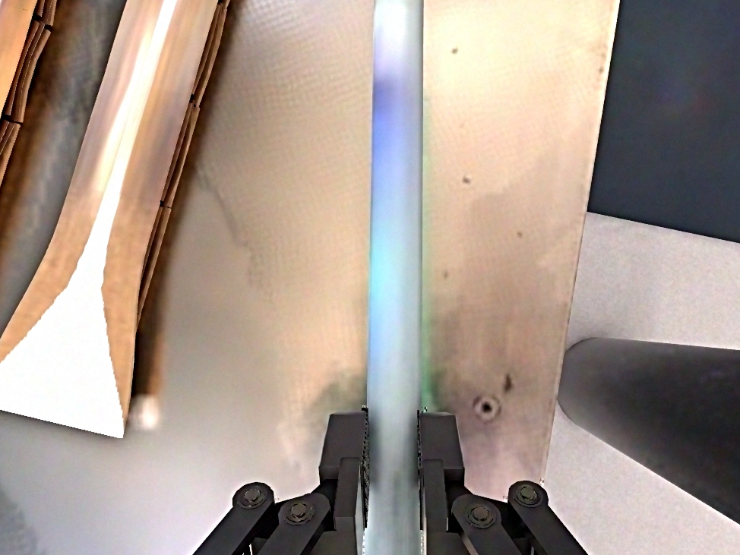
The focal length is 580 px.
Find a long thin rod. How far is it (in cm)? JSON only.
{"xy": [402, 112], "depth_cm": 14.0}
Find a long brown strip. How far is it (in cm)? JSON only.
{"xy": [128, 132], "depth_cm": 20.3}
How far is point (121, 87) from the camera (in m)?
0.21
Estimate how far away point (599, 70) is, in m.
0.22
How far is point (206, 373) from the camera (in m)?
0.20
